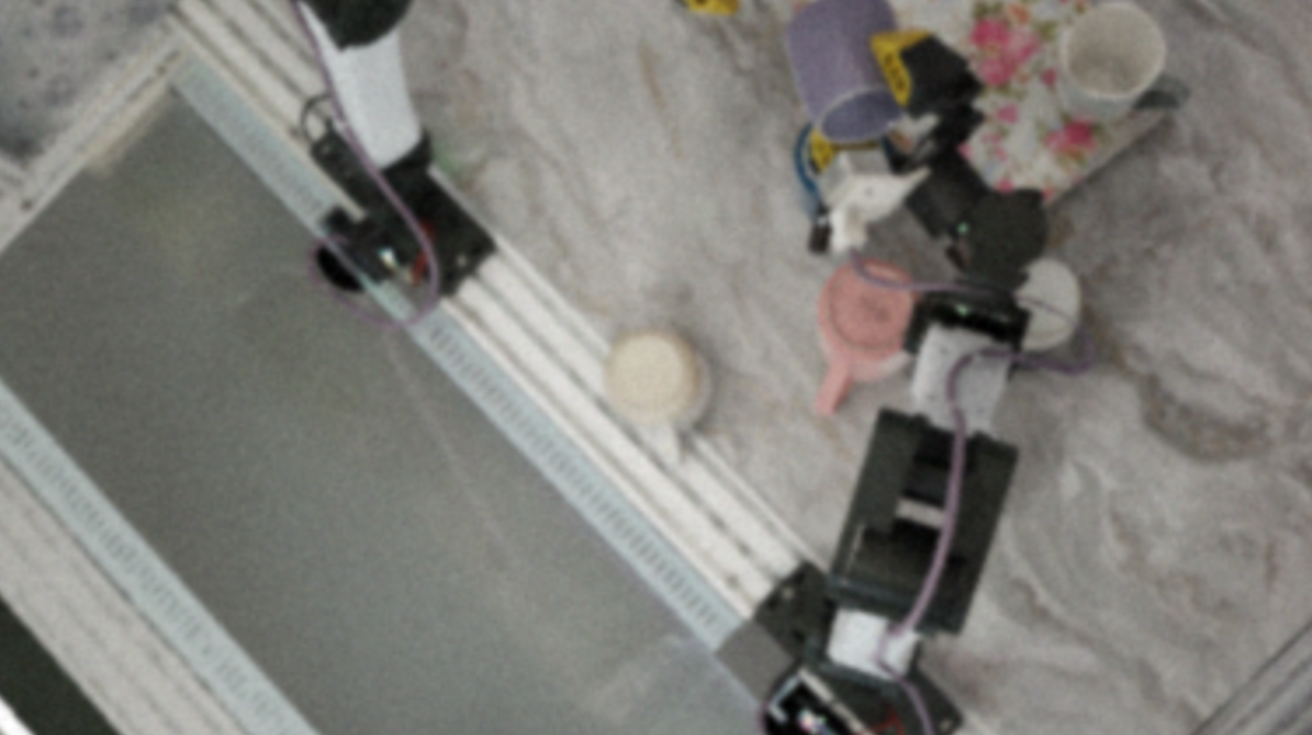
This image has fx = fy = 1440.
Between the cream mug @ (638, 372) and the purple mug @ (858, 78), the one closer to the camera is the purple mug.
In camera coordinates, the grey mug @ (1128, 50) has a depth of 4 ft.
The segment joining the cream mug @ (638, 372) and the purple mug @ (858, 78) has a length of 1 ft.
